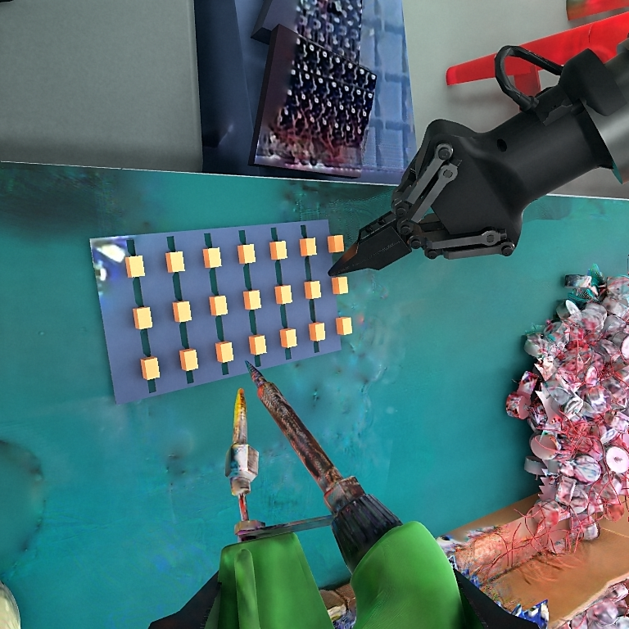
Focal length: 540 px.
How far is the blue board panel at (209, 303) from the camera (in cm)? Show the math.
True size ≈ 16.7 cm
Edges: (103, 321), (347, 282)
Size in pixels = √((347 - 103)² + (321 - 282)²) = 247 px
Depth = focal length · true size / size in pixels = 540 · 16.7 / 247 = 36.5 cm
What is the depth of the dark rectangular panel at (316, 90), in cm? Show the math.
True size ≈ 20.0 cm
Edges: (303, 172), (324, 47)
Size in pixels = √((324 - 303)² + (172 - 47)²) = 127 px
Depth = focal length · true size / size in pixels = 540 · 20.0 / 127 = 85.0 cm
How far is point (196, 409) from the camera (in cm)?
34.5
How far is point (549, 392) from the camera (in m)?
0.476
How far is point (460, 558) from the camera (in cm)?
45.9
